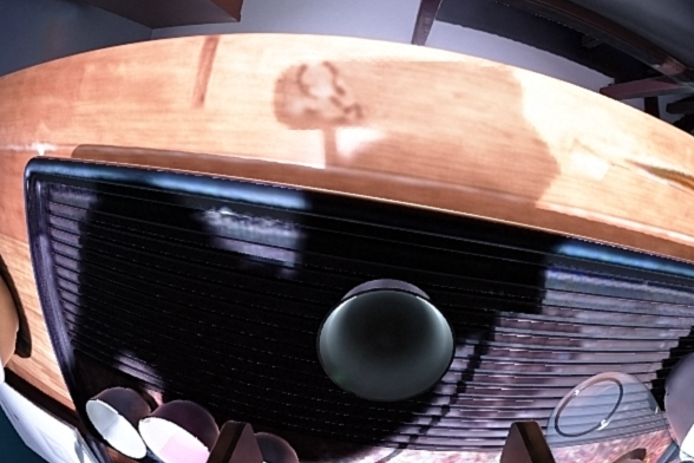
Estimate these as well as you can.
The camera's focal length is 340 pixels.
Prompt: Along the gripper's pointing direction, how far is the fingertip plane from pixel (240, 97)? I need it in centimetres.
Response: 12.5 centimetres

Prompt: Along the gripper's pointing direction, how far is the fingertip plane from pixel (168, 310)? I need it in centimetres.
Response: 7.8 centimetres

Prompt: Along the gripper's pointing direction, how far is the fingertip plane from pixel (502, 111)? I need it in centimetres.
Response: 12.4 centimetres

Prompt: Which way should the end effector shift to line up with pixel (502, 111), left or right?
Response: right

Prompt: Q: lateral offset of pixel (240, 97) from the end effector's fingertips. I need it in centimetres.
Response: left: 8.7 centimetres

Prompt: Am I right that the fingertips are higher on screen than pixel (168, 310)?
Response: no

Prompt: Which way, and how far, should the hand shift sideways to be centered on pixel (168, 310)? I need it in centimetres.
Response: left: 12.6 centimetres

